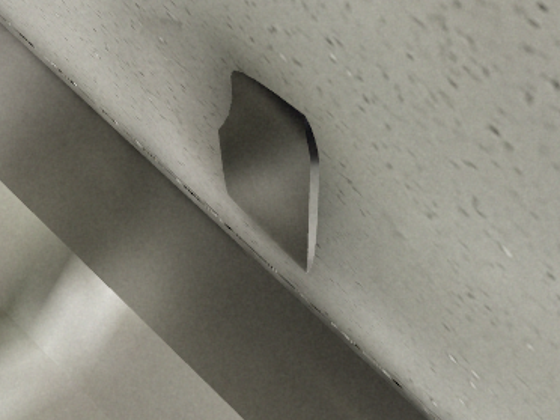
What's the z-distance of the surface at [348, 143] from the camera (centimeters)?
43.4 cm
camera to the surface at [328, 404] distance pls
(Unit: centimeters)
93.3 cm
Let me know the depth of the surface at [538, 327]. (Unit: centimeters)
41.9 cm
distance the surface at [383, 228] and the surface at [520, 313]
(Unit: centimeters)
8.5 cm
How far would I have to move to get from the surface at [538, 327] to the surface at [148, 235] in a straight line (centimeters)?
64.4 cm
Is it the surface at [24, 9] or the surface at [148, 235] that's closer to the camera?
the surface at [24, 9]
